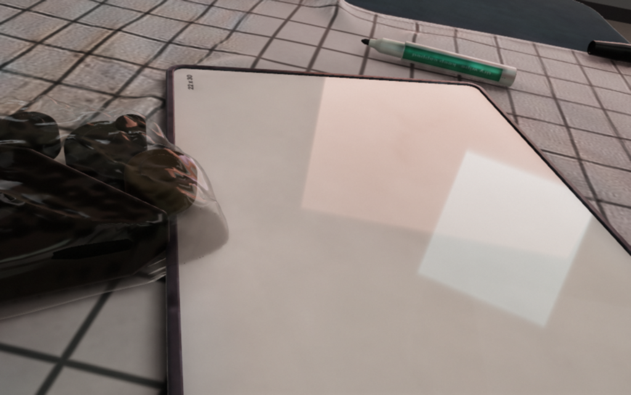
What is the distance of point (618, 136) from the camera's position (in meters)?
0.418

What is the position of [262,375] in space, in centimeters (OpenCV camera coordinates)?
(-1.8, 6.0, 19.5)

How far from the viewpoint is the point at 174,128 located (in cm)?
31.2

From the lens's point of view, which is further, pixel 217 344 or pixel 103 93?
pixel 103 93

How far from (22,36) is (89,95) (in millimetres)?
95

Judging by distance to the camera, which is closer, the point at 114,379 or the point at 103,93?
the point at 114,379

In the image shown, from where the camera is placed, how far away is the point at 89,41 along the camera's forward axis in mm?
404

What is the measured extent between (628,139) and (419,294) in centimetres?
26.7

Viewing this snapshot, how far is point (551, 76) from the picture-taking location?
0.497 metres

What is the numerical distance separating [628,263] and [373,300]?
13.7 centimetres

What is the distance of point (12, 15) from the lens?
0.419 m

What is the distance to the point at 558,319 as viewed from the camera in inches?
9.45

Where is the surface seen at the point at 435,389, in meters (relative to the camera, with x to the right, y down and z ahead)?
(0.042, 0.067, 0.201)

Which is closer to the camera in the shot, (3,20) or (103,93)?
(103,93)

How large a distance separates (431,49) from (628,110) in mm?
166

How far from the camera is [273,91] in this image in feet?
1.208

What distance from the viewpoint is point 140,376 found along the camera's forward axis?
0.196 meters
